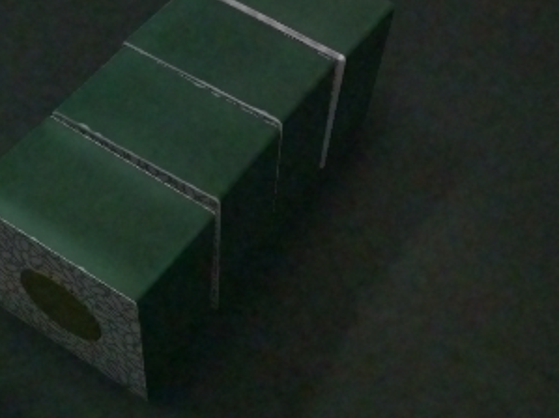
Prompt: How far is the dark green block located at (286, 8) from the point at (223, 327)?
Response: I get 6.7 centimeters.

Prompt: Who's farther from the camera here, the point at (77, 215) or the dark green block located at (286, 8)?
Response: The dark green block located at (286, 8) is farther.

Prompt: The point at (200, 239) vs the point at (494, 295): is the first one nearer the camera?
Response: Yep

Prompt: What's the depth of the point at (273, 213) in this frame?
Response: Around 20.4 centimeters.

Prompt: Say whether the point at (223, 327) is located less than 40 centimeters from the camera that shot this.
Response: Yep

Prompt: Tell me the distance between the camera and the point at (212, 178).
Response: I'd say 17.2 centimeters.

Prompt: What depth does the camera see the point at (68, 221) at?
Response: 16.4 centimeters, roughly.

